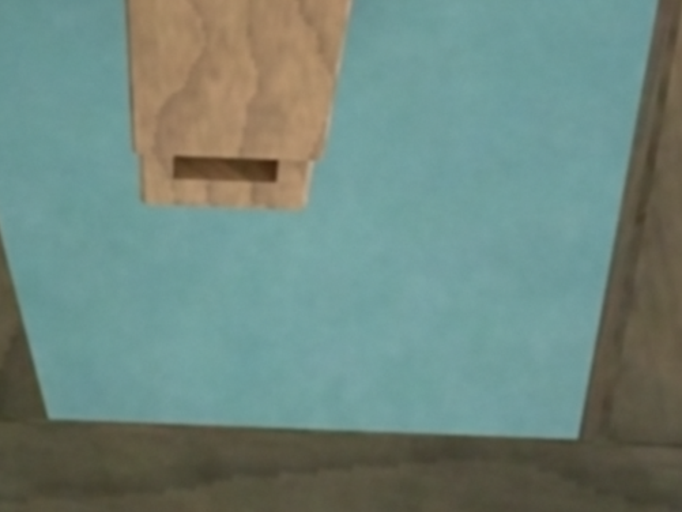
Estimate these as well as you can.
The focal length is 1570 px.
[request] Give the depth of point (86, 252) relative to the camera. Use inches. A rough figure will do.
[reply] roughly 12in
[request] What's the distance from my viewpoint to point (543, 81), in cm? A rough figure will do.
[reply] roughly 26cm
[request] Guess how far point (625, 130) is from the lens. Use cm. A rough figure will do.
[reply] roughly 27cm
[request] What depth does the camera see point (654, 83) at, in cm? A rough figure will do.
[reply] roughly 12cm
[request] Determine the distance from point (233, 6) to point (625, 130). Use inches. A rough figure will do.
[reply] roughly 5in
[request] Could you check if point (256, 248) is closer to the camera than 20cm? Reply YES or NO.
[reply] NO
